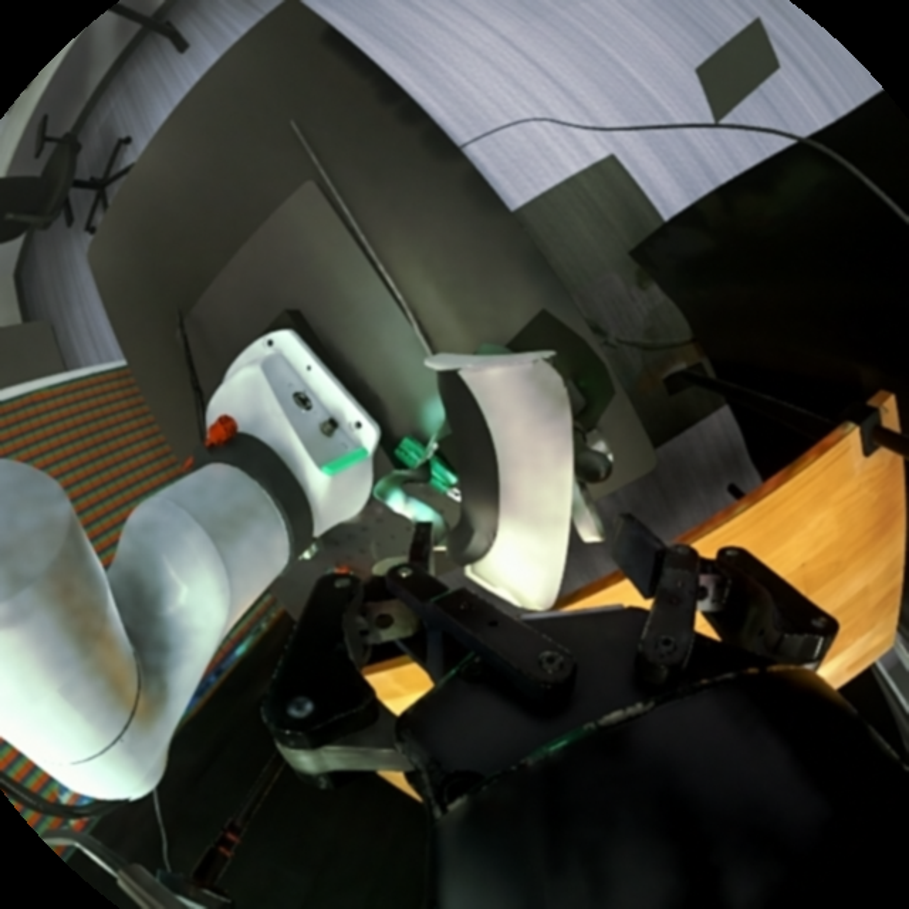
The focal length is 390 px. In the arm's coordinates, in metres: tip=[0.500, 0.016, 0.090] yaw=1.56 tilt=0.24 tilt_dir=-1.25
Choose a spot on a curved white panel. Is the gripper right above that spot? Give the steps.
Curved white panel: pixel (524, 502)
Spot straight below the gripper: (524, 502)
Gap right in the image ≈ 0.000 m
Gap up in the image ≈ 0.000 m
Image right, in the arm's axes = (cos(yaw), sin(yaw)) = (cos(1.56), sin(1.56)) = (0.011, 1.000)
Image up, in the arm's axes = (-sin(yaw), cos(yaw)) = (-1.000, 0.011)
Move = gap right × image right + gap up × image up = 0.000 × (0.011, 1.000) + 0.000 × (-1.000, 0.011) = (0.000, 0.000) m
Goal = tip + move = (0.500, 0.016) + (0.000, 0.000) = (0.500, 0.016) m
Distance to move = √(0.000² + 0.000²) = 0.000 m
Lined up (within 0.02 m)? 0.000 < 0.02, so yes
